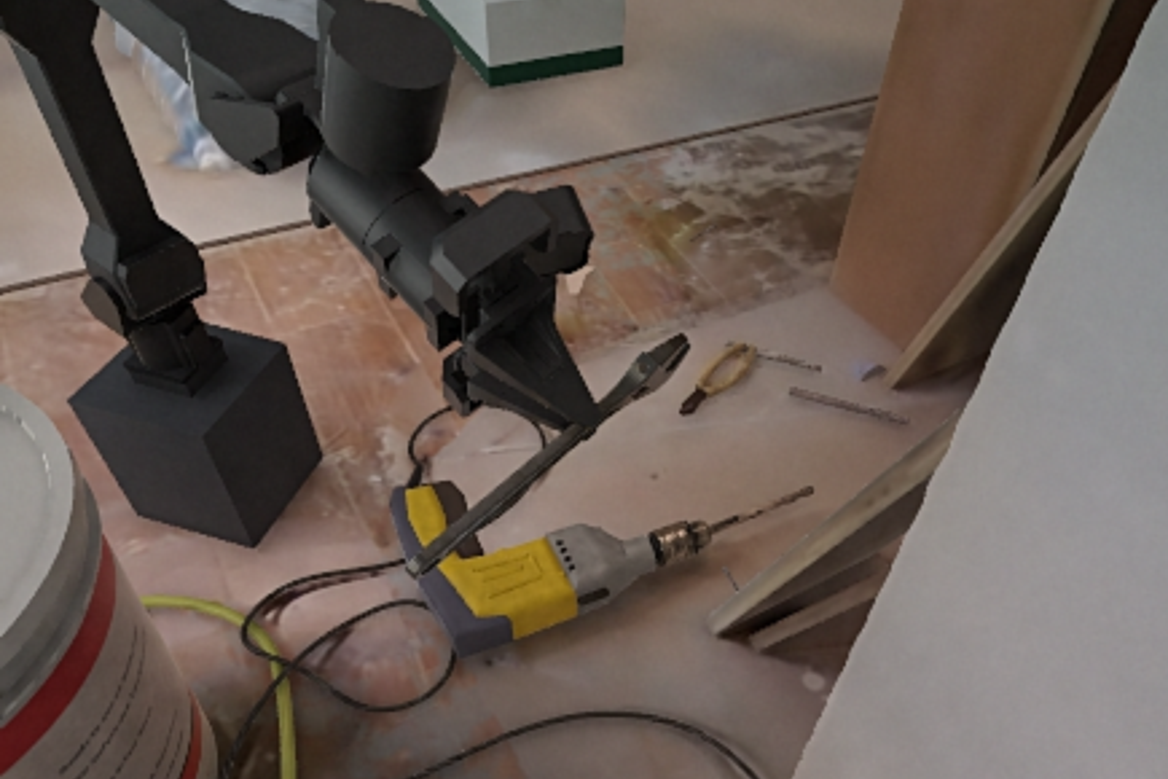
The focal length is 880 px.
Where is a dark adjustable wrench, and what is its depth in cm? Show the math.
Location: (653, 361)
Edges: (415, 579), (687, 338)
Span in the image = √((687 - 415)² + (579 - 338)²) = 363 px
Real span ≈ 19.5 cm
Depth = focal length · real span / span in the image = 880 · 19.5 / 363 = 47.3 cm
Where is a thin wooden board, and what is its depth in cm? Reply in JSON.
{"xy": [766, 635], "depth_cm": 88.4}
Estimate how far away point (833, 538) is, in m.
0.655
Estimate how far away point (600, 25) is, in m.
1.669
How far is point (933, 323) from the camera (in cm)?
109.5
